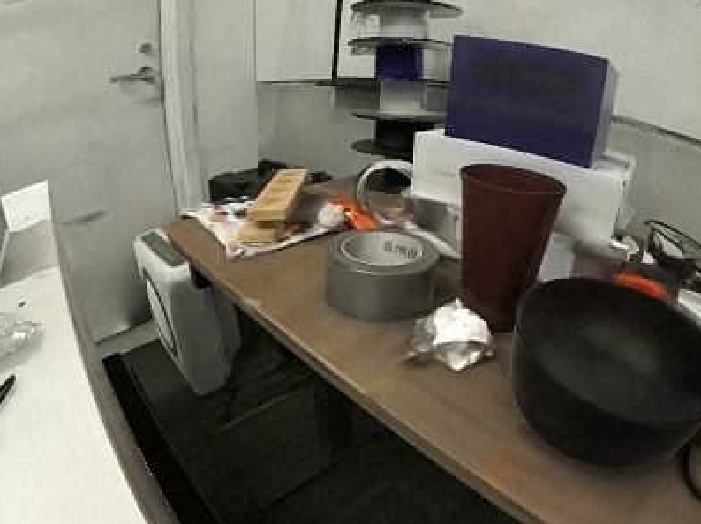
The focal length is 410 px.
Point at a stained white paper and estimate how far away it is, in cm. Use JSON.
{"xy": [302, 226], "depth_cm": 54.8}
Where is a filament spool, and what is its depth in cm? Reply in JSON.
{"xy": [414, 23], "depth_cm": 57.4}
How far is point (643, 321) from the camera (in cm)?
30.6
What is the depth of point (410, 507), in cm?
95.0
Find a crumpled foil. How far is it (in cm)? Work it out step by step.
Pixel: (447, 341)
Edges: (424, 351), (485, 321)
Size in pixels = sqrt((485 - 424)**2 + (351 - 321)**2) = 68 px
Physical size ~ 5.5 cm
Distance from the camera = focal length * physical size / size in pixels = 410 * 5.5 / 68 = 33.2 cm
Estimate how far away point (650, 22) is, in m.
0.461
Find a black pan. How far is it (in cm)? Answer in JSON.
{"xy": [634, 389], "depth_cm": 28.3}
